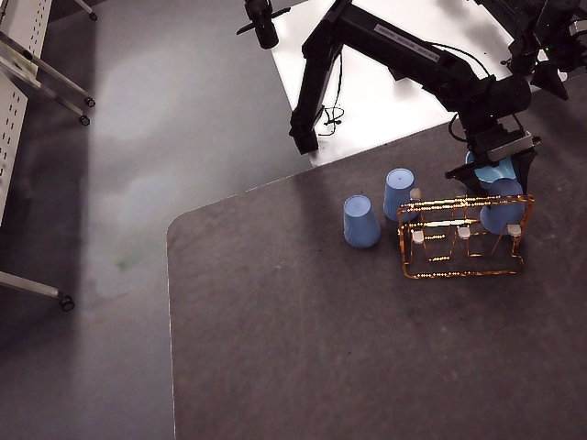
If you measured from the camera, would the gold wire cup rack at column 519, row 233 or the blue cup at column 359, row 215 be closer? The gold wire cup rack.
Farther one, the point at column 498, row 96 or the point at column 485, row 275? The point at column 485, row 275.
If I drew a straight line from the gold wire cup rack at column 519, row 233 to the point at column 498, row 96, how long would it be (cm)? A rough figure will do. 24cm.
Estimate how far from the lens the point at column 497, row 233 is. In cm, please. A rough figure will do. 85cm.
Between the point at column 477, row 136 and the point at column 234, row 319, which is further from where the shot was taken? The point at column 234, row 319.
